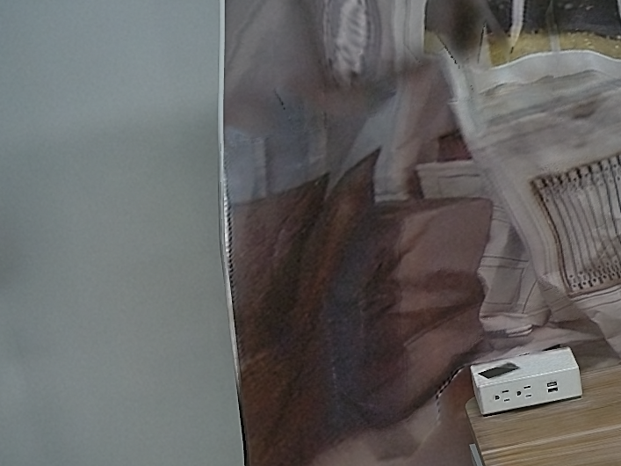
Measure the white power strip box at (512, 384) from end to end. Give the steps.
True span: about 14.4 cm
Endpoints: (474, 392), (579, 371)
Apparent span = sqrt((579 - 474)^2 + (392 - 371)^2) = 107 px
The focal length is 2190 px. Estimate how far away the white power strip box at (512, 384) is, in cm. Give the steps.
Depth = focal length * true span / apparent span = 2190 * 14.4 / 107 = 294.7 cm
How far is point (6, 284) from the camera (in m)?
3.671
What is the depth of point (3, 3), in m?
3.495
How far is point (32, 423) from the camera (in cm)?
377.1
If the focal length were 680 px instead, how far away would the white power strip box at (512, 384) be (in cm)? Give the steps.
Depth = focal length * true span / apparent span = 680 * 14.4 / 107 = 91.5 cm
